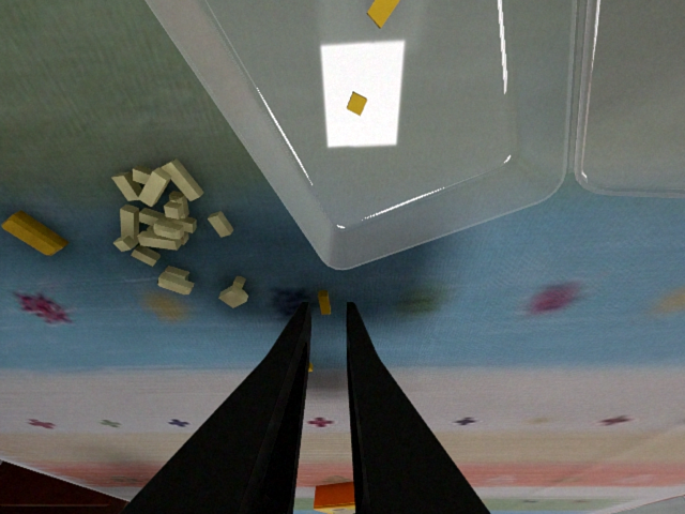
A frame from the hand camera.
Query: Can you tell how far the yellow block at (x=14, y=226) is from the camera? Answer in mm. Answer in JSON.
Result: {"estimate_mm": 92}
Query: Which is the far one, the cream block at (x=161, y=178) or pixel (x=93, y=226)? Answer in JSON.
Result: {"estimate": "pixel (x=93, y=226)"}
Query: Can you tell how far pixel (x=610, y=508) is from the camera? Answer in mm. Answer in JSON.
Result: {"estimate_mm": 453}
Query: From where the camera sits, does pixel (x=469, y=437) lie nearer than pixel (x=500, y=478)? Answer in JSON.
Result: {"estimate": true}
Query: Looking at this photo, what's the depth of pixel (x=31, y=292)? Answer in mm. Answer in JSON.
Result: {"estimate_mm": 120}
